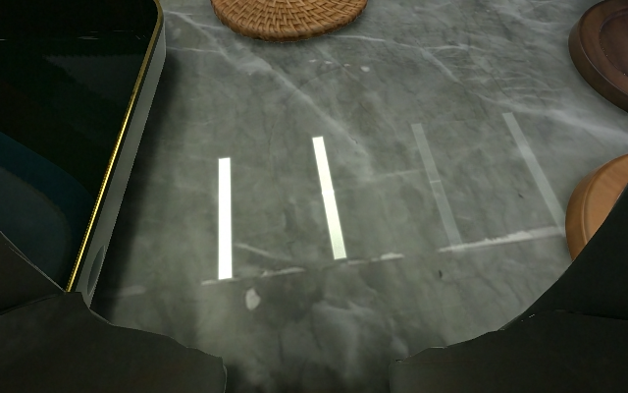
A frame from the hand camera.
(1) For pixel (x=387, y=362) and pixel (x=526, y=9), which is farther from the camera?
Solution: pixel (x=526, y=9)
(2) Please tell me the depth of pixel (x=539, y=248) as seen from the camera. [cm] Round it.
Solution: 11
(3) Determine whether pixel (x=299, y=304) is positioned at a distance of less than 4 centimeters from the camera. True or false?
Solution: false
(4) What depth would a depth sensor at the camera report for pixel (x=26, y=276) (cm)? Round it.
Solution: 3
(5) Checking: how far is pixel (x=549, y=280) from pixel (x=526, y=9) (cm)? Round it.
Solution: 16
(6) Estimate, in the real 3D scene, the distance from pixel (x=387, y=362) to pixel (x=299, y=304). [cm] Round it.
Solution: 4
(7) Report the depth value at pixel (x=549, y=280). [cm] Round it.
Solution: 10
